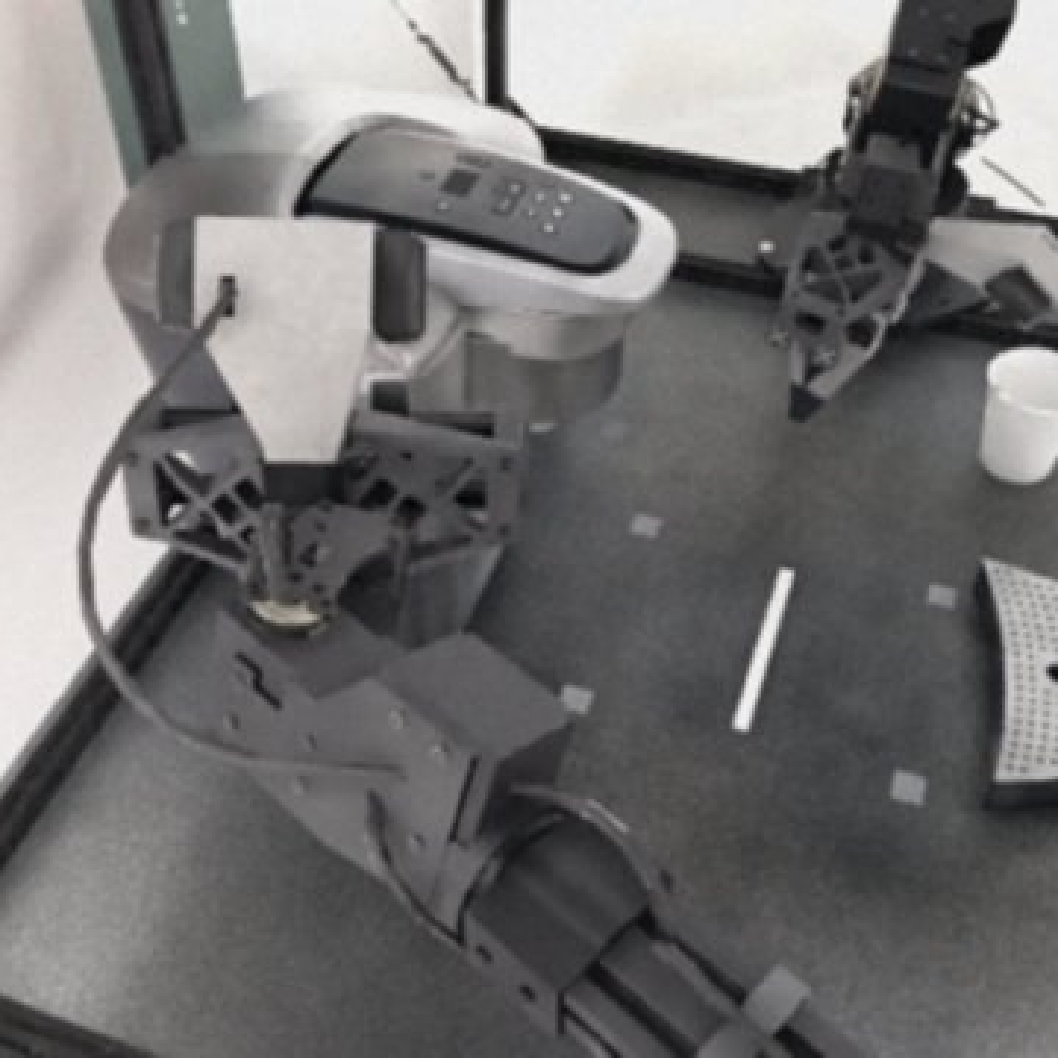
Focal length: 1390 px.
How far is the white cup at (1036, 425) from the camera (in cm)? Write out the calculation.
Real size ≈ 10.0 cm
Edge pixels: (1031, 481), (1045, 349)
Size in pixels = √((1045 - 1031)² + (481 - 349)²) = 133 px
Depth = focal length × real size / size in pixels = 1390 × 10.0 / 133 = 104.5 cm
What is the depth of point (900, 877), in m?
0.83
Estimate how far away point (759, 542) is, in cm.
102.9
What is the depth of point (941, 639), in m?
0.96
